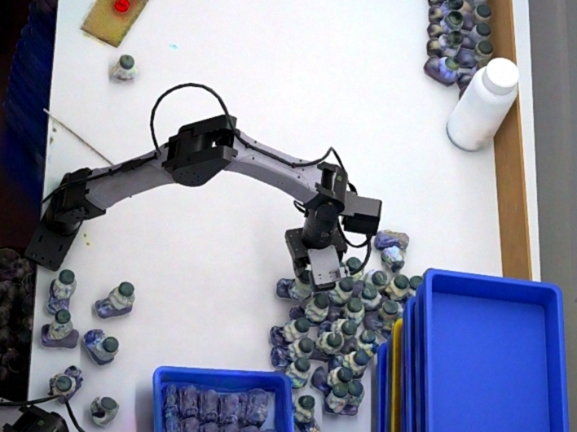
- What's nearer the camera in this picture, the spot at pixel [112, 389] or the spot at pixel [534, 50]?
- The spot at pixel [112, 389]
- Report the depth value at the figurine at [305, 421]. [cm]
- Approx. 438 centimetres
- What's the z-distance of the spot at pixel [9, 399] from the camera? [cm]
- Approx. 470 centimetres
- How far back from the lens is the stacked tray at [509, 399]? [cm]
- Approx. 421 centimetres
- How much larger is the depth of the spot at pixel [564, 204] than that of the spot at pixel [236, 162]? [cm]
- Approx. 71 centimetres
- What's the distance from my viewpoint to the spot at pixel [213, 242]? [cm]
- Approx. 455 centimetres
